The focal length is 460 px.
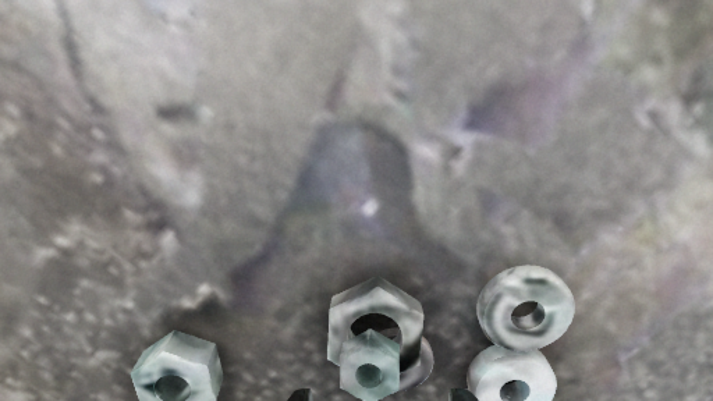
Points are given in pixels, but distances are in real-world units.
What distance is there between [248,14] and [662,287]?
4.58 inches

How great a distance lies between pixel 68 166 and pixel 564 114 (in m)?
0.110

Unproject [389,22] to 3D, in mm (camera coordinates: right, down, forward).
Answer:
(7, -35, 91)

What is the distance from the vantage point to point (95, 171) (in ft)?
0.339

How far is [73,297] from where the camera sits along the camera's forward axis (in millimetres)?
116

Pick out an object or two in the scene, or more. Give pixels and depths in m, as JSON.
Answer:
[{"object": "hex nut", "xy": [378, 378], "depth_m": 0.103}, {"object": "washer", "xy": [492, 295], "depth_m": 0.109}]

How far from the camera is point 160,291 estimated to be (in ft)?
0.378

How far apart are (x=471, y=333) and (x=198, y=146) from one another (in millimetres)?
82

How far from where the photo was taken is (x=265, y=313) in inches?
4.63

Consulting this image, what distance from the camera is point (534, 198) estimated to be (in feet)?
0.345

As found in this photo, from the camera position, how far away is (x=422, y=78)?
9.5 centimetres

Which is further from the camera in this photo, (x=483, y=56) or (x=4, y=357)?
(x=4, y=357)

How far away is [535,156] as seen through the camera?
0.102m

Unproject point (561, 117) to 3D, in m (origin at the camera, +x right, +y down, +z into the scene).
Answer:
(0.044, -0.018, 0.099)

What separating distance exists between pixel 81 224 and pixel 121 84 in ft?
0.119

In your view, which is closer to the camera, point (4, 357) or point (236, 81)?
point (236, 81)

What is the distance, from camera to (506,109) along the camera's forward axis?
3.85 inches
